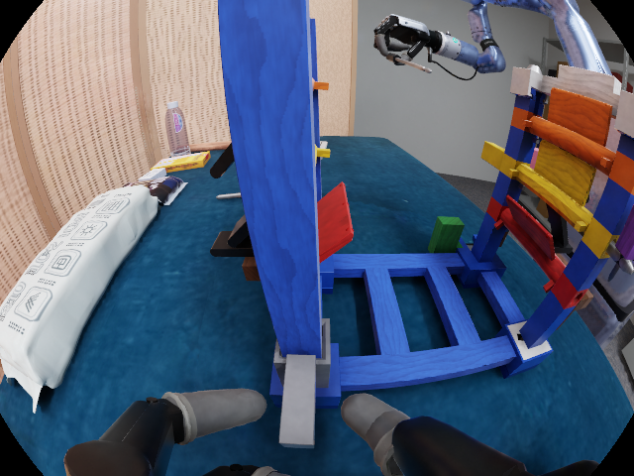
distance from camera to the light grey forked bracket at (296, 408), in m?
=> 0.089 meters
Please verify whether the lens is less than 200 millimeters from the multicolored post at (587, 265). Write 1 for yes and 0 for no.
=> 1
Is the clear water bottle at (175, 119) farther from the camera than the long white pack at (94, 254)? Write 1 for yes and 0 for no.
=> 1
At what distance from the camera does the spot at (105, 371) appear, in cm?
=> 14.6 centimeters
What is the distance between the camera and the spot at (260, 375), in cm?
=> 16.9 centimeters
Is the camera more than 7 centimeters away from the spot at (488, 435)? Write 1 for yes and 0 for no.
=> 1
